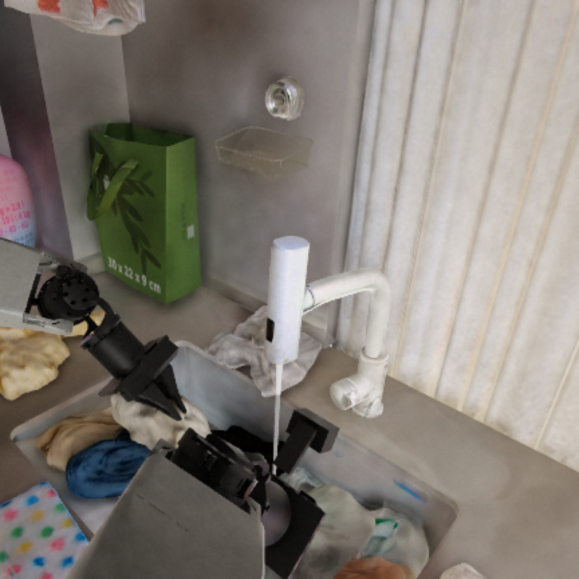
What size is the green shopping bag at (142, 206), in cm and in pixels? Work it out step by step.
Real span ≈ 34.0 cm
Edges: (139, 124), (146, 294)
Span in pixels = √((146 − 139)² + (294 − 124)²) = 170 px
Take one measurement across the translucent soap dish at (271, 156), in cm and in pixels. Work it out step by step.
Real span ≈ 14.8 cm
Edges: (217, 140), (309, 161)
Span in pixels = √((309 − 217)² + (161 − 140)²) = 94 px
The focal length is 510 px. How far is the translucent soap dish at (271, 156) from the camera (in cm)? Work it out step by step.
Distance from the camera = focal length × real span / span in pixels = 510 × 14.8 / 94 = 80.3 cm
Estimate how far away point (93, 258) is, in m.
1.09
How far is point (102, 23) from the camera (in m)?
0.53
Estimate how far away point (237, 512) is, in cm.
32.2
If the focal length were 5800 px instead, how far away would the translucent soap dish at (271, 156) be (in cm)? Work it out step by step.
Distance from the camera = focal length × real span / span in pixels = 5800 × 14.8 / 94 = 913.2 cm
